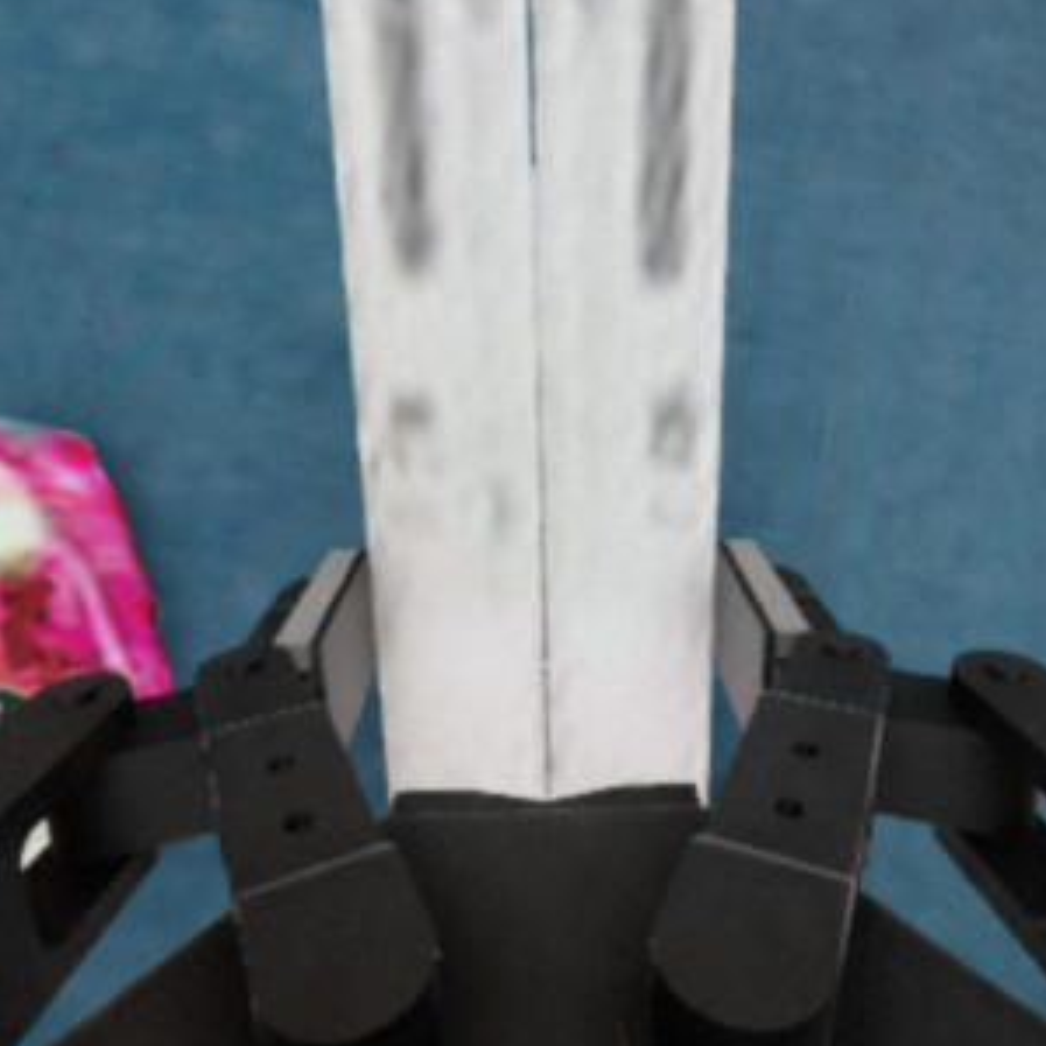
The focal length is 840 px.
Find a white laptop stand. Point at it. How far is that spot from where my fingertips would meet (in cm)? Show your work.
Where the fingertips would meet: pixel (544, 599), depth ≈ 15.2 cm
White laptop stand: pixel (571, 400), depth ≈ 13.9 cm
Ahead = object depth - fingertip depth = 13.9 - 15.2 = -1.3 cm
Right of the fingertips ≈ 0.5 cm
Down from the fingertips ≈ -3.5 cm
Straight-line distance = √(ahead² + right² + down²) = √((-1.3)² + 0.5² + (-3.5)²) = 3.8 cm
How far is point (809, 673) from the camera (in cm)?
10.3
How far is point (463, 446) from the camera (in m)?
0.141
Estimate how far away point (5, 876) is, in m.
0.082
